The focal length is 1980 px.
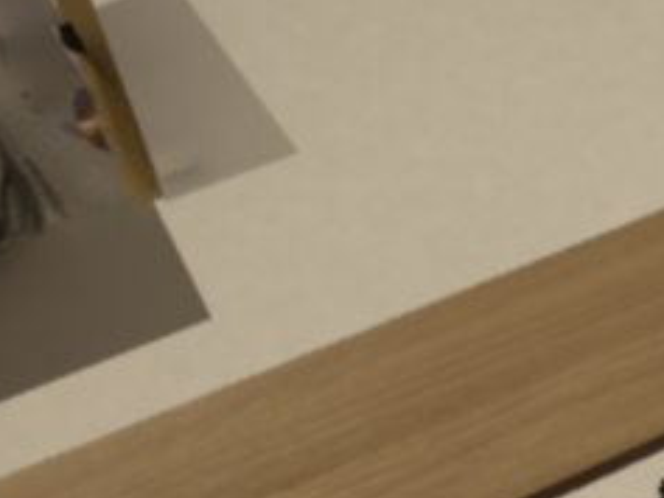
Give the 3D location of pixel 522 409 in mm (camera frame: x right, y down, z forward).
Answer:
(104, 89, 1084)

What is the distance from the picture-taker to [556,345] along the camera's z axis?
3.647 ft

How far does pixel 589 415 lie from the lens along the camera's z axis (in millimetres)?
1074

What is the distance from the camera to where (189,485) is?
1084 mm

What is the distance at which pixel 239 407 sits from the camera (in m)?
1.116

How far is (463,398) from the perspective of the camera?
109.6cm

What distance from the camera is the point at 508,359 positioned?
1.110 m

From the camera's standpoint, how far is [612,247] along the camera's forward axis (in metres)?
1.156

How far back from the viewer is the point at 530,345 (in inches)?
43.88

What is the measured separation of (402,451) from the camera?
107.7cm
